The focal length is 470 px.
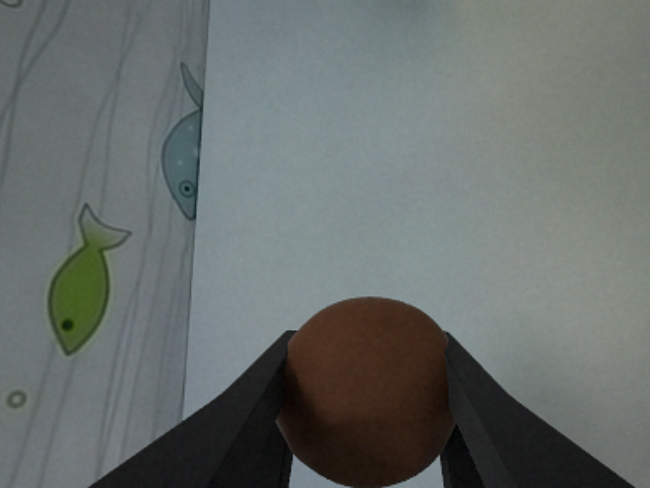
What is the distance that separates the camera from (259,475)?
9.7 centimetres

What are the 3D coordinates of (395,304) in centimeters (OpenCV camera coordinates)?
(1.6, 1.4, 10.3)

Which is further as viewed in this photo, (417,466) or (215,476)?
(417,466)

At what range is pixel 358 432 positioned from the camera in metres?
0.089

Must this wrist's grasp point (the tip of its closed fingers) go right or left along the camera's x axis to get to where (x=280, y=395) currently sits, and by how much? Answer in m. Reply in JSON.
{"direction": "left", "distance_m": 0.019}

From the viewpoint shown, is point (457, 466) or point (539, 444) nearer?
point (539, 444)

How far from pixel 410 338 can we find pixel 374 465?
0.026 m

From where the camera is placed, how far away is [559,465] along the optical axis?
5.9 cm

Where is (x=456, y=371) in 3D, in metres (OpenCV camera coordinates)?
(0.025, 0.024, 0.087)

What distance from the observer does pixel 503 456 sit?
0.200 feet

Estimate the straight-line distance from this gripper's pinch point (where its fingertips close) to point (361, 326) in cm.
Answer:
2.4

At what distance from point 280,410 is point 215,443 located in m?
0.028

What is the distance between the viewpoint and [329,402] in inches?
3.49

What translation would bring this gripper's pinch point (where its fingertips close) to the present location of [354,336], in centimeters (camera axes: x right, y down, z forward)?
(-0.4, -0.8, -2.3)

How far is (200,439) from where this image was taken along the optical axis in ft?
0.223

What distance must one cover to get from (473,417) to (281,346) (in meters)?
0.044

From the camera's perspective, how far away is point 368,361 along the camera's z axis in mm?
91

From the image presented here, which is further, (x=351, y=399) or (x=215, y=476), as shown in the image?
(x=351, y=399)

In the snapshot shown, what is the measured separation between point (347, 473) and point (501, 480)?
4.2 centimetres

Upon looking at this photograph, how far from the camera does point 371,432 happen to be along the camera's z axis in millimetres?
89

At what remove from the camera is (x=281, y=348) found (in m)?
0.101

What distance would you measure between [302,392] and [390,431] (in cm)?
1.8

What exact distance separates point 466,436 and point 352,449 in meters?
0.023

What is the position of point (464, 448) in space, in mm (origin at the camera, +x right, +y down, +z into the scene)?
(29, 43, 97)
